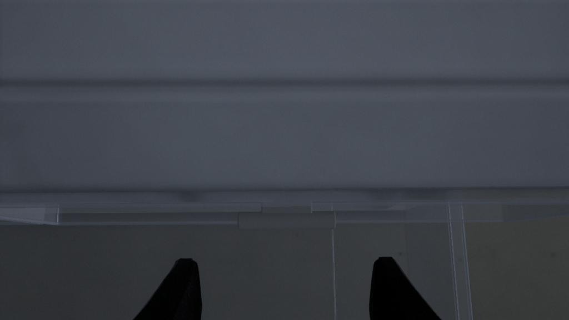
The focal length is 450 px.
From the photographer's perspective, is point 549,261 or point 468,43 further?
point 549,261

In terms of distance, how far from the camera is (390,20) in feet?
0.300

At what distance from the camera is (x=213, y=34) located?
90 mm

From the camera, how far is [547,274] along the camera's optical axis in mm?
310

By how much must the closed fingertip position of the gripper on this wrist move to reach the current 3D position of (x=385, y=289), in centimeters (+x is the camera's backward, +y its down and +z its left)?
(2.0, -0.3, -2.6)

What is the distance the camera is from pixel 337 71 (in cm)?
8.9

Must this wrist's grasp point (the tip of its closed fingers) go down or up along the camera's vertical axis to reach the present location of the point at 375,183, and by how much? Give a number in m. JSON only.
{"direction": "up", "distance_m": 0.032}

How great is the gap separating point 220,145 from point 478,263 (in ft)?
0.917

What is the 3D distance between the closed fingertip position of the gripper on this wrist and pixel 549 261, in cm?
25.4

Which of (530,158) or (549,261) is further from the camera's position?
(549,261)

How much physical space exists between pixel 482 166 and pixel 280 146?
37mm

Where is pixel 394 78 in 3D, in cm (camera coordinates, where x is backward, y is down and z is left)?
(-8.9, -1.6, -2.1)

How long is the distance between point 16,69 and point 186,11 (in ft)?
0.113

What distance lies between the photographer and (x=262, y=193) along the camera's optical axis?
8.5 centimetres

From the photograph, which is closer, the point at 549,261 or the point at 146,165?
the point at 146,165

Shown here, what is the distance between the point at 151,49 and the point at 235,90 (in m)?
0.020

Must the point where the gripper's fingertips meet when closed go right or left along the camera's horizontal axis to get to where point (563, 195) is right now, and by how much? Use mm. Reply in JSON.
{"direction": "right", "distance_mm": 56}

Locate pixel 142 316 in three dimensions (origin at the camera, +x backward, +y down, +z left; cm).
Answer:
(-10.6, 3.7, 3.3)

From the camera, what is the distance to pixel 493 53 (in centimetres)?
9.0

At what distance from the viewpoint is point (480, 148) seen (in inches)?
3.27

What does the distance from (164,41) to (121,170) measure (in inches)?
1.07

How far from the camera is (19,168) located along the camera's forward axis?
3.20 inches

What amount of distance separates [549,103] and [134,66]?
0.079 metres

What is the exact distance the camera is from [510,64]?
0.090 meters

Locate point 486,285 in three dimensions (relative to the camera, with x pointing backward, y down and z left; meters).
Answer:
(-0.307, 0.085, -0.137)
